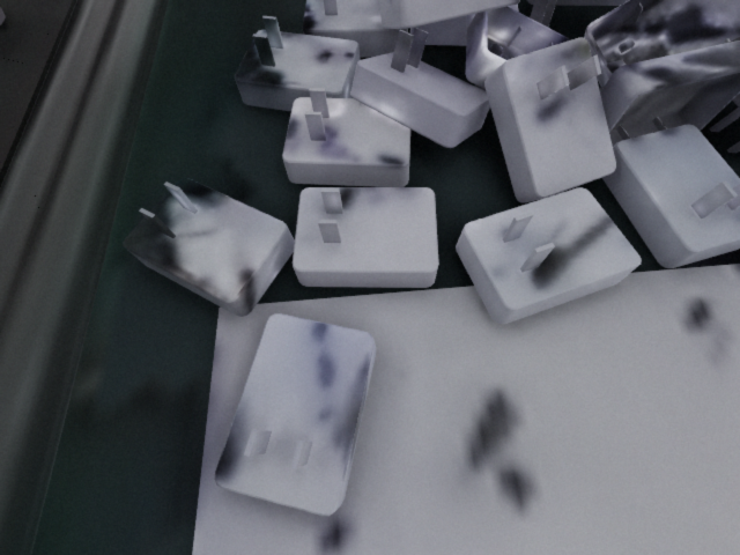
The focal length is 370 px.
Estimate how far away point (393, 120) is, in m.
0.159
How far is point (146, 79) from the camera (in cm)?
19.3
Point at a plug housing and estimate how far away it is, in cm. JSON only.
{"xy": [215, 234], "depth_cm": 13.8}
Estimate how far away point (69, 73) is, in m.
0.195
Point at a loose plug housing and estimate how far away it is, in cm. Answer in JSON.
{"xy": [391, 246], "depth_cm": 13.5}
